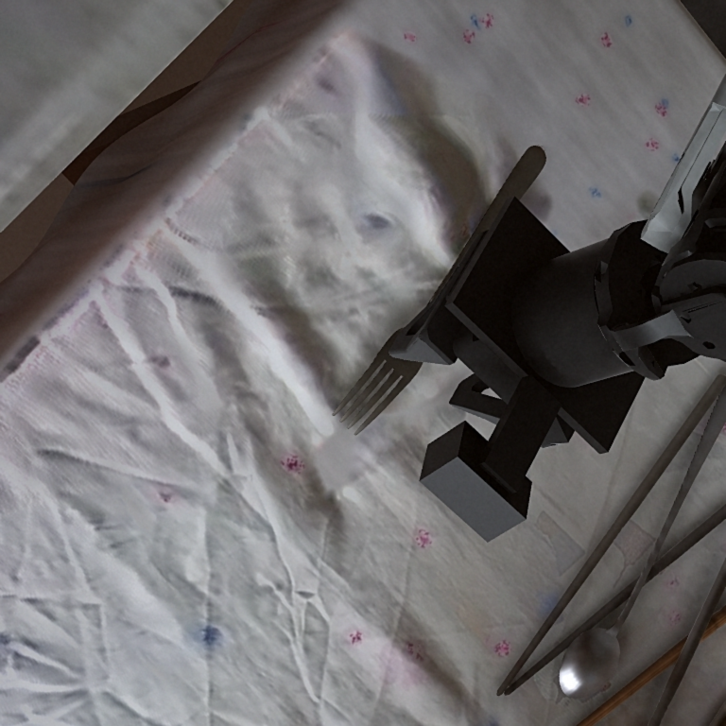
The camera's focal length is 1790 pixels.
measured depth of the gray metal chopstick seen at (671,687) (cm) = 98.6
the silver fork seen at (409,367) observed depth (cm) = 91.5
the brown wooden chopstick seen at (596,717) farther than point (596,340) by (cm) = 22.7
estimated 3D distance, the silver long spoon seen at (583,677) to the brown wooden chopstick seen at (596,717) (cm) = 2.5
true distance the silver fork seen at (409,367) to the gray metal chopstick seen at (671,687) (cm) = 24.0
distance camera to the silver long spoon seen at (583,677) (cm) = 96.2
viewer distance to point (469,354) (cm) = 78.7
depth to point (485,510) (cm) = 74.5
